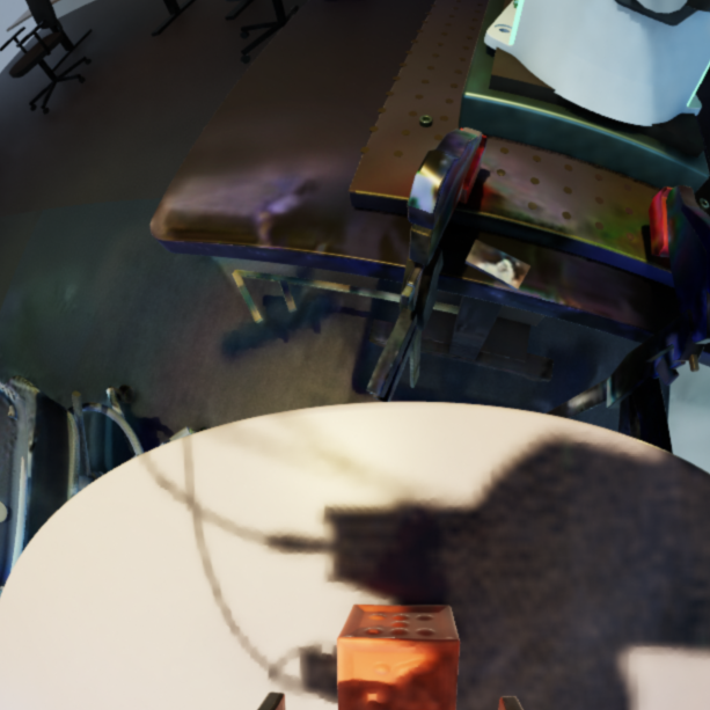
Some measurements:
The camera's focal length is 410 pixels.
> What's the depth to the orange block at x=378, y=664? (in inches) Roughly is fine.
6 in
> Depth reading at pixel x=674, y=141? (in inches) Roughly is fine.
8 in
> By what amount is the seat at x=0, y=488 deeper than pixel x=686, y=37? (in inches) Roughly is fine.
15 in
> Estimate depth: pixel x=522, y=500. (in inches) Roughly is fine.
8 in
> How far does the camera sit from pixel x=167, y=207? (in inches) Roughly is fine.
13 in
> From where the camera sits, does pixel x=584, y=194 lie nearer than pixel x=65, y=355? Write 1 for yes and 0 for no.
1
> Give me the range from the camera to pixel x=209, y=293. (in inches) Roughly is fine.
60 in
